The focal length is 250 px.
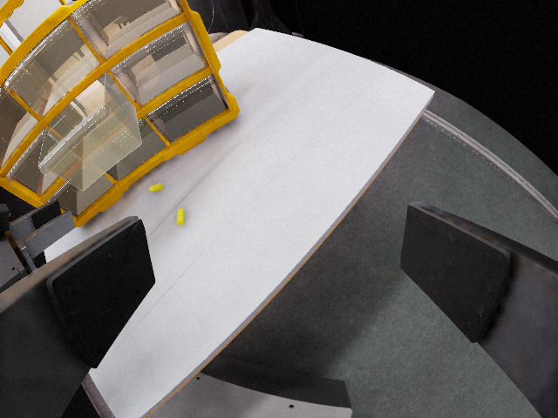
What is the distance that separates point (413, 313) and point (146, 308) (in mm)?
858

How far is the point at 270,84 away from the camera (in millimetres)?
448

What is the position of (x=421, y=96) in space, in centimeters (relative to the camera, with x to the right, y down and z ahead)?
(26.1, -20.6, 37.6)

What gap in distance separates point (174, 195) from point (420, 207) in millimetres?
374

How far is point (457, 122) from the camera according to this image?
3.464ft

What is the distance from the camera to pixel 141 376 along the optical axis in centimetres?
26.7

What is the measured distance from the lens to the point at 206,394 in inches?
19.79

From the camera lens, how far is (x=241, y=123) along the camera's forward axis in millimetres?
415

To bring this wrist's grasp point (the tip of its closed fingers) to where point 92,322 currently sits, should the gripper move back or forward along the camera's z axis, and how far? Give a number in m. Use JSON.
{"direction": "back", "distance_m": 0.037}

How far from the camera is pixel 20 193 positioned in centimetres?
25.1

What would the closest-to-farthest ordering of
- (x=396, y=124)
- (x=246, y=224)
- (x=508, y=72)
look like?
(x=246, y=224)
(x=396, y=124)
(x=508, y=72)

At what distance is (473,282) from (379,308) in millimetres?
895

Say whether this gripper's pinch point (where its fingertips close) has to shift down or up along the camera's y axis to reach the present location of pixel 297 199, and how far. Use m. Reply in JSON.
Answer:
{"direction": "up", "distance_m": 0.025}

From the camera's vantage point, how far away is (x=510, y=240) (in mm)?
39

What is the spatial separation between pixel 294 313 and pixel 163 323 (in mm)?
641

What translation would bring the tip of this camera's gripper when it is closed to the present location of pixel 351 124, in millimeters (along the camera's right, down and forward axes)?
(116, -146, 294)

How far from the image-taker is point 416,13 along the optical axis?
2.747 feet

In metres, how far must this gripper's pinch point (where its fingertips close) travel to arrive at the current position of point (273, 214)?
0.256

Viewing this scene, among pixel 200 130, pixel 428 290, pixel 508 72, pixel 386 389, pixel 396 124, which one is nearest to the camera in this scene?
pixel 428 290

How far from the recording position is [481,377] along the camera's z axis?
1.931ft

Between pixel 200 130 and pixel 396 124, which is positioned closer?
pixel 396 124

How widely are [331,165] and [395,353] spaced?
30.27 inches

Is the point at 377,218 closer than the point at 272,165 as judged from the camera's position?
No

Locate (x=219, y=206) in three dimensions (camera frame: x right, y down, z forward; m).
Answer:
(-0.086, -0.003, 0.354)

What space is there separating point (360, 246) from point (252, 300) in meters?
0.709

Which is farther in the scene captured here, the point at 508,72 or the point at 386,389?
the point at 508,72

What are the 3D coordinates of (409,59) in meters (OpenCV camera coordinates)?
(0.748, -0.858, 1.127)
